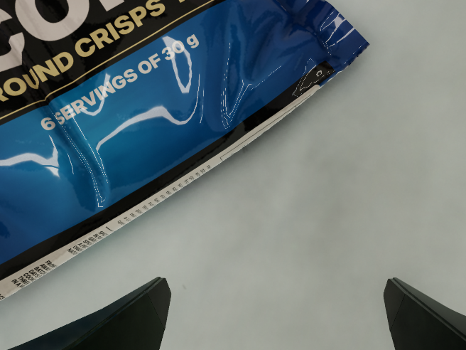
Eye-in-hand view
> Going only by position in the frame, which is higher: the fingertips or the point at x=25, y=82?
the point at x=25, y=82
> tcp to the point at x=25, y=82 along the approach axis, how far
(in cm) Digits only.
8.0
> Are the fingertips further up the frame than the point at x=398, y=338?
yes
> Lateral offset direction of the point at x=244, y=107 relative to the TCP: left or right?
left
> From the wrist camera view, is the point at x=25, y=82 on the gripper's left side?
yes
